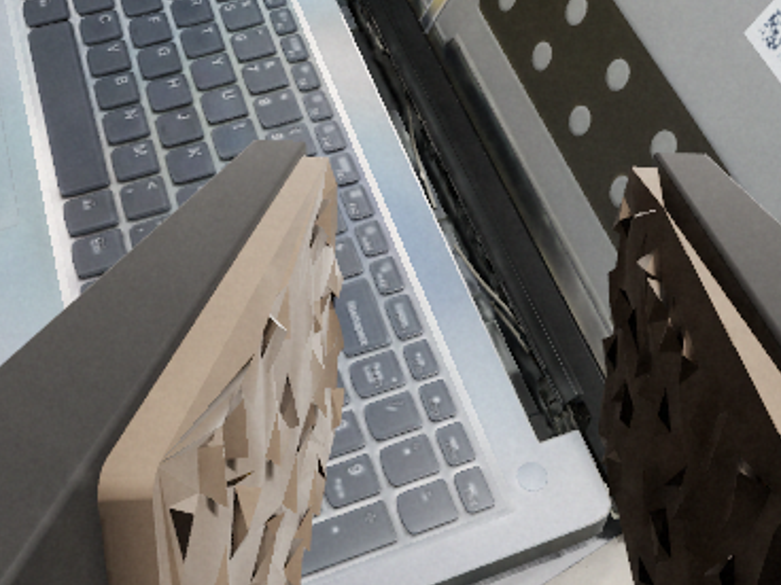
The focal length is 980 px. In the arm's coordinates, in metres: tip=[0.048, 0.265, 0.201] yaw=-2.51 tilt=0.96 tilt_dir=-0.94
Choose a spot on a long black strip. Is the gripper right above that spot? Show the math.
Long black strip: at (578, 367)
Where the gripper would land: below the picture
Offset right in the picture ≈ 0.035 m
Offset up in the picture ≈ 0.101 m
Picture right, in the arm's axes = (cos(yaw), sin(yaw)) = (cos(-2.51), sin(-2.51)) = (-0.807, -0.590)
Picture up, in the arm's axes = (-sin(yaw), cos(yaw)) = (0.590, -0.807)
Move = offset right × picture right + offset up × picture up = 0.035 × (-0.807, -0.590) + 0.101 × (0.590, -0.807) = (0.031, -0.102) m
Target = tip + move = (0.048, 0.265) + (0.031, -0.102) = (0.079, 0.163) m
Length of the move = √(0.031² + (-0.102)²) = 0.107 m
Lined up (within 0.02 m)? 0.107 ≥ 0.02, so no
